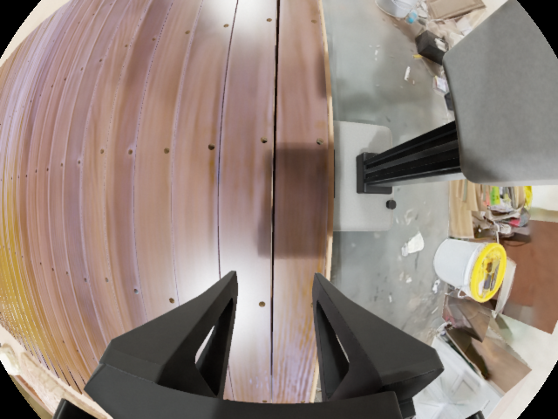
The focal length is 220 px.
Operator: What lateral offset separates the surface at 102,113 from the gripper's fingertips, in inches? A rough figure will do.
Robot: Left 7 in.
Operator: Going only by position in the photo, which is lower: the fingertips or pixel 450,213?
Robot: The fingertips.
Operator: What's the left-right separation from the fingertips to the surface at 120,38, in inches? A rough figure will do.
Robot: Left 7 in.
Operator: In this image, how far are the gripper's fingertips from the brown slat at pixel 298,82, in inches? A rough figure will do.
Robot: 6 in.
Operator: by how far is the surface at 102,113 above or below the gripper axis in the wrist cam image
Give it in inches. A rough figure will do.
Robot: Up 4 in.
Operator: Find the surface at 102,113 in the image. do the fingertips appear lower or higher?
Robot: Lower.
